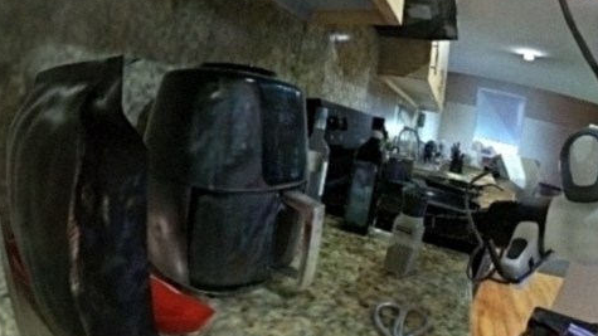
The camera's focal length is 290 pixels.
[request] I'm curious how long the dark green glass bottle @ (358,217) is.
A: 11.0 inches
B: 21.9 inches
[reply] A
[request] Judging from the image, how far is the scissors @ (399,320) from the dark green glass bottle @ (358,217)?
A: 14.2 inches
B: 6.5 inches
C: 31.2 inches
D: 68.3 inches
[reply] A
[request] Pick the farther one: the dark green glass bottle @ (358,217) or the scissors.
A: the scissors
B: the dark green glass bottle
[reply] B
